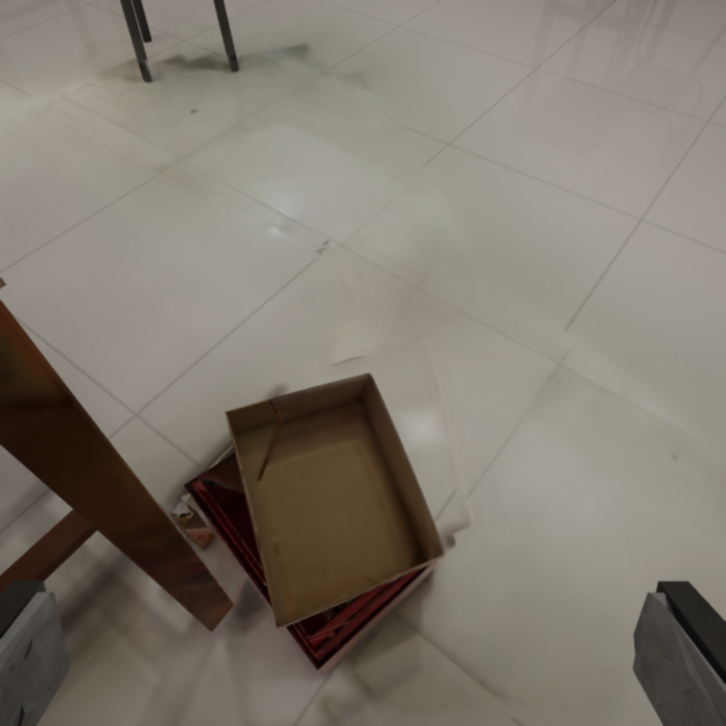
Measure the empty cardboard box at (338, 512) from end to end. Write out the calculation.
Real size ≈ 32.7 cm
Opposite edges: (303, 389), (362, 594)
Size in the image = √((362 - 303)² + (594 - 389)²) = 213 px
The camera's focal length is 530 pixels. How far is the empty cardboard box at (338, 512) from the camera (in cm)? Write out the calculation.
Depth = focal length × real size / size in the image = 530 × 32.7 / 213 = 81.4 cm
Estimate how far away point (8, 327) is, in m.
0.301
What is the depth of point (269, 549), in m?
0.791
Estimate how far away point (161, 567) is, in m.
0.599
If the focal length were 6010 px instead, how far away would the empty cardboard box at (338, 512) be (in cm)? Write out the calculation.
Depth = focal length × real size / size in the image = 6010 × 32.7 / 213 = 922.7 cm
